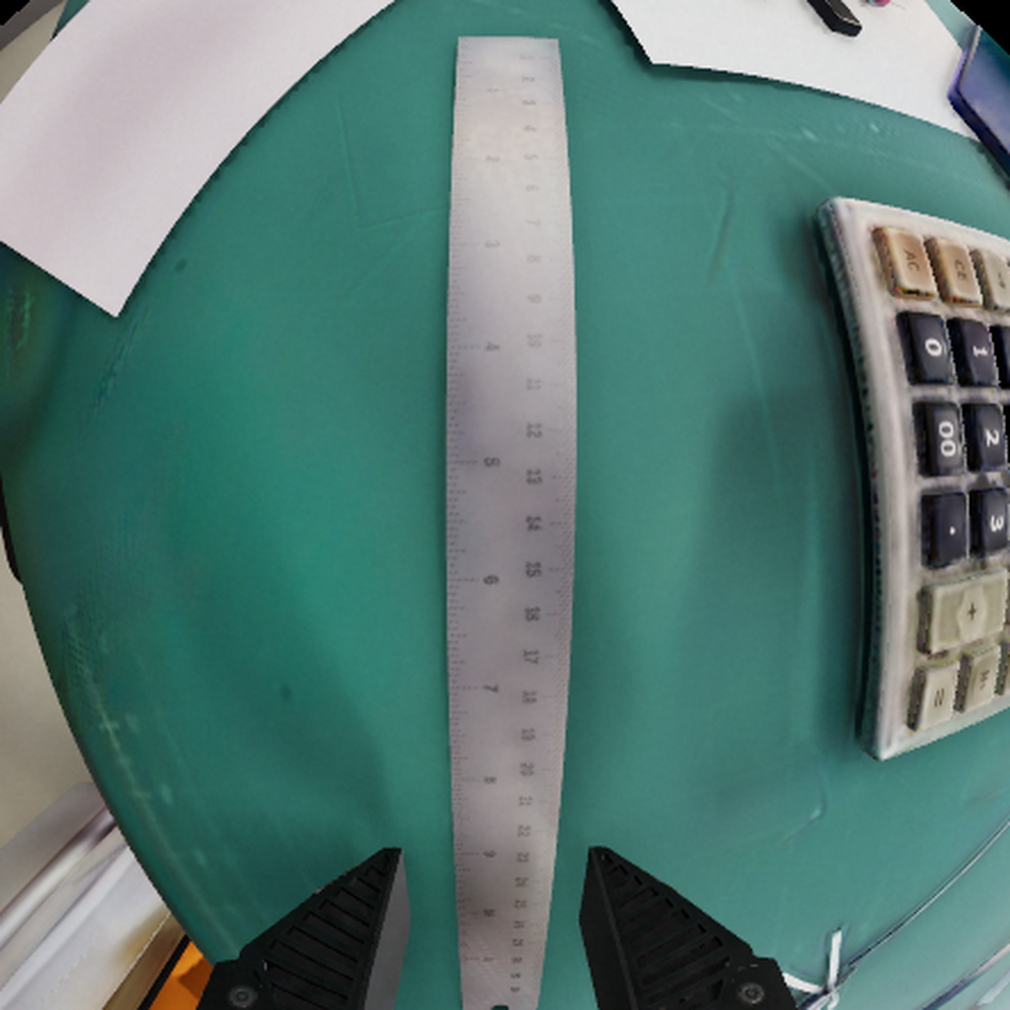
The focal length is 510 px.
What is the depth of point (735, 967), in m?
0.064
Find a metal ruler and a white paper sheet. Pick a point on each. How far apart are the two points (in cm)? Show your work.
Metal ruler: pixel (505, 101), depth ~ 8.8 cm
White paper sheet: pixel (96, 165), depth ~ 8.7 cm
Difference in the image plane ~ 12.9 cm
Depth difference = 8.8 - 8.7 = 0.1 cm
Straight-line distance = sqrt(difference in the image plane**2 + depth difference**2) = sqrt(12.9**2 + 0.1**2) = 12.9 cm
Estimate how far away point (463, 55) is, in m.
0.085
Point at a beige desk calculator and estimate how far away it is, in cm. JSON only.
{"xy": [979, 329], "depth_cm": 7.9}
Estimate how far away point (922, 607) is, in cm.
9.8
